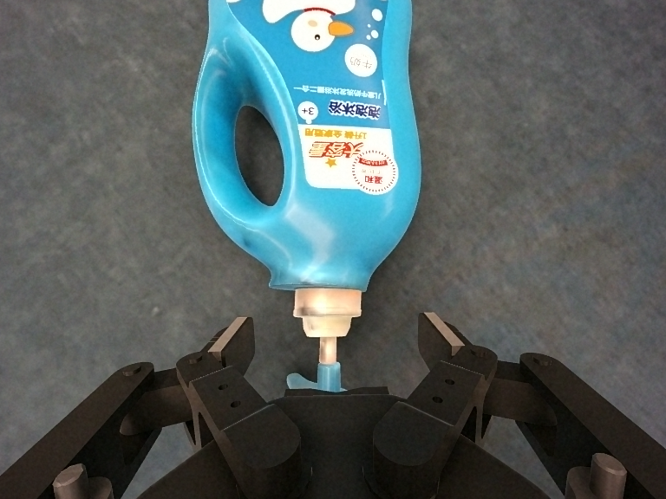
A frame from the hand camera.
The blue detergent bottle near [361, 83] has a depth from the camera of 0.148 metres.
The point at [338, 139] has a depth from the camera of 0.140 metres.
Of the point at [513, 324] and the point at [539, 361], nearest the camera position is the point at [539, 361].
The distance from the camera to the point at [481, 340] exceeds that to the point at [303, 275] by 0.058 metres.
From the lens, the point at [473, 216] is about 0.208 metres away.
